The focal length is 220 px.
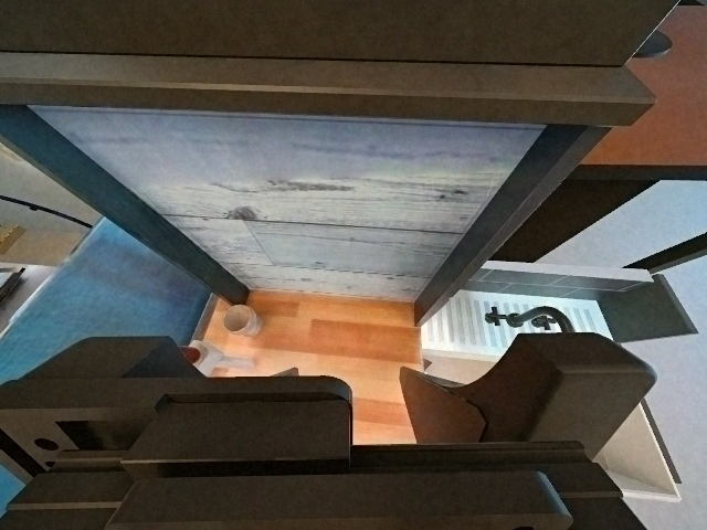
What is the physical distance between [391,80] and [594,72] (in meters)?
0.091

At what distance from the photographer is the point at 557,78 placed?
0.096m

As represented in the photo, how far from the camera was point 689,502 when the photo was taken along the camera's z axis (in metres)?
0.680

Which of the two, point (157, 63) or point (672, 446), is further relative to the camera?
point (672, 446)

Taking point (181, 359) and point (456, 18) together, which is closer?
point (181, 359)

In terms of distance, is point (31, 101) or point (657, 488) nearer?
point (31, 101)

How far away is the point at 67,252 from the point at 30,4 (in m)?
1.673

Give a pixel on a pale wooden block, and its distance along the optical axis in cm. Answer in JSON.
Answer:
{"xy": [210, 350], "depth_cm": 25.4}

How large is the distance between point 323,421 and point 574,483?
3.5 cm

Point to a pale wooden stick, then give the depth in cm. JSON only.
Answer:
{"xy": [246, 364], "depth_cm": 35.3}

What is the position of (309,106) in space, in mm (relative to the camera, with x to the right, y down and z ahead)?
(-20, -73, 102)

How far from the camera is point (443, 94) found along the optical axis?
0.093 meters

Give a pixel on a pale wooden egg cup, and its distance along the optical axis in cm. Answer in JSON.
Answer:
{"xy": [233, 325], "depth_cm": 37.7}

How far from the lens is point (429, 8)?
88mm

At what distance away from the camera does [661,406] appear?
2.602 feet

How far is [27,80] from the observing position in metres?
0.103

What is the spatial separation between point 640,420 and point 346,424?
590mm

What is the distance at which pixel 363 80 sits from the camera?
9.8 centimetres

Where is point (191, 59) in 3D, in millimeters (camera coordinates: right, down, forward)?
(-81, -103, 110)

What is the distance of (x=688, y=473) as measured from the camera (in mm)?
711
